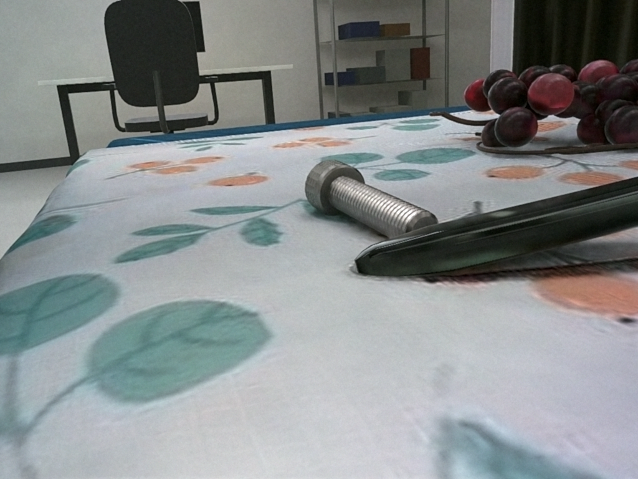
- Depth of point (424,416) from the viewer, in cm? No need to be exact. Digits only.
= 7
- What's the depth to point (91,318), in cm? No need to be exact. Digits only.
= 10
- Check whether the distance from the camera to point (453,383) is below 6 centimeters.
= No
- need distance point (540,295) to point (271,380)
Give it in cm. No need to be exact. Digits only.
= 5
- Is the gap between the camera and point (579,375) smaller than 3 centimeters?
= No
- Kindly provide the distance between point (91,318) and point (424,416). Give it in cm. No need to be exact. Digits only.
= 6
